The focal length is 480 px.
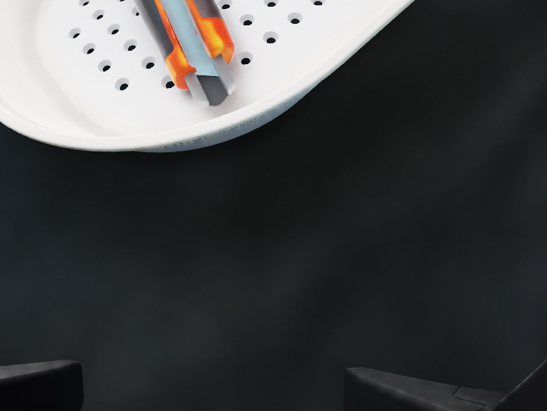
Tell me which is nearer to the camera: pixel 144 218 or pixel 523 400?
pixel 523 400

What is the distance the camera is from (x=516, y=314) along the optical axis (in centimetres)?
16.3

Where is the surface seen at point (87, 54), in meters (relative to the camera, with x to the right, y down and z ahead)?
(-0.091, -0.072, 0.211)

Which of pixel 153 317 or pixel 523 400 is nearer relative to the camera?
pixel 523 400

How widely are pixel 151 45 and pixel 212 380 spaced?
0.492 ft

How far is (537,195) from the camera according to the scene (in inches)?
6.94

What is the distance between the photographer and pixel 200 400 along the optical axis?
162mm

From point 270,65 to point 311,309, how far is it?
104 millimetres

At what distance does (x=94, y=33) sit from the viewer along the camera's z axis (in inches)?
8.49

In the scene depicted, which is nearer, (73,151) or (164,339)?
(164,339)

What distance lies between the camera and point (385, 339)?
0.165 meters

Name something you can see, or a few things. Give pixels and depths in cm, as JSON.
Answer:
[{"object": "utility knife", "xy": [191, 66], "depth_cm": 18.5}]

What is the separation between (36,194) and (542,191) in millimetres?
217

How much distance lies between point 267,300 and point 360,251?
0.125 ft

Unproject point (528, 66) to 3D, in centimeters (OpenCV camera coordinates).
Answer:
(12.1, -6.2, 19.5)

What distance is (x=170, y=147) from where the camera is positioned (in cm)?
16.5

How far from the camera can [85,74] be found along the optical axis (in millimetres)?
207

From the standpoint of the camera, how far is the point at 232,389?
16.3 cm
